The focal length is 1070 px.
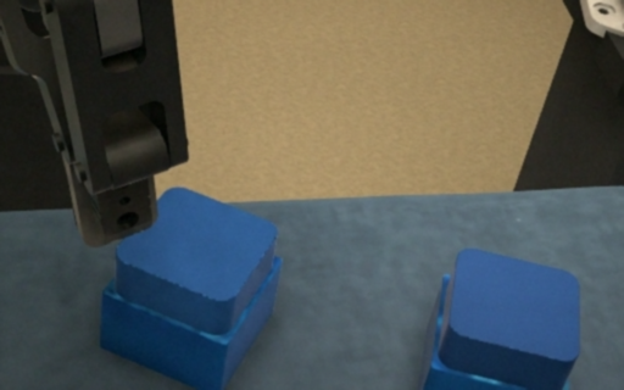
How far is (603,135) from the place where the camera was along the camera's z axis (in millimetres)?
798

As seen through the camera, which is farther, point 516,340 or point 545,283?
point 545,283

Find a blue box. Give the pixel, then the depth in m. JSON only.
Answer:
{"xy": [187, 273], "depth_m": 0.469}

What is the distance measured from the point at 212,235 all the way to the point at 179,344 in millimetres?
51

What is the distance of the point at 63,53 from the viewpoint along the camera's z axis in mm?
219

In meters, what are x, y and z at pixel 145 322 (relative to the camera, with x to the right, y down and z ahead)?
(-0.075, 0.058, 0.483)

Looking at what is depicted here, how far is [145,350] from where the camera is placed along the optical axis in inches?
19.49

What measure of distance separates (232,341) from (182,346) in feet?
0.08

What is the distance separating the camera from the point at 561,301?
491 mm

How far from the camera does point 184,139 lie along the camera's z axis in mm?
249

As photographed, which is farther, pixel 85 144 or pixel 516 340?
pixel 516 340

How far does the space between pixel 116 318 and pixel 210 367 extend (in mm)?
49

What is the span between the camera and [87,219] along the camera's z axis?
0.948 feet

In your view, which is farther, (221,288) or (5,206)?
(5,206)

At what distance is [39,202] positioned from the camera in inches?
28.96

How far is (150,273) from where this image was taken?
0.47 meters

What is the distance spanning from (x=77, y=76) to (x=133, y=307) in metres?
0.27

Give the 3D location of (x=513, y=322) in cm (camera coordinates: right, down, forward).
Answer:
(9.0, 5.7, 47.6)
